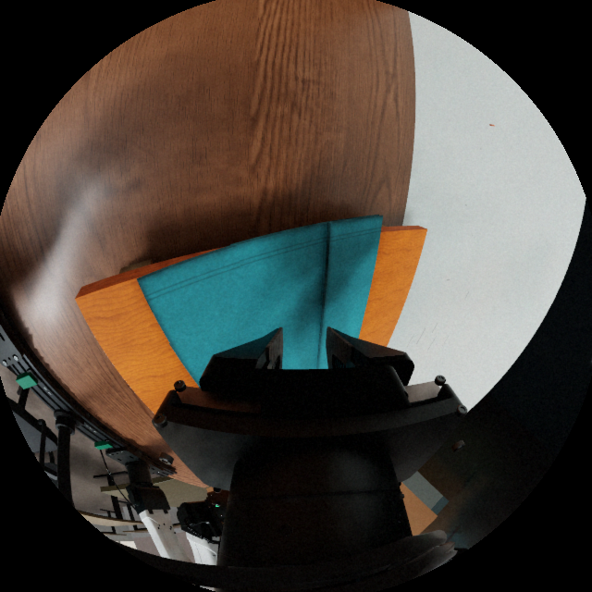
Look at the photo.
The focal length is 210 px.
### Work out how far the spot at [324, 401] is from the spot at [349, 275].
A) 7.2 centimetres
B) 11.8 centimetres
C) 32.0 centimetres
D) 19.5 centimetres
D

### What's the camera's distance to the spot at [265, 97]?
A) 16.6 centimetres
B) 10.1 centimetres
A

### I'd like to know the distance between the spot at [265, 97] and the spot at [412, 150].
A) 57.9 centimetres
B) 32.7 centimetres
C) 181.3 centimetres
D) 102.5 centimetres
B

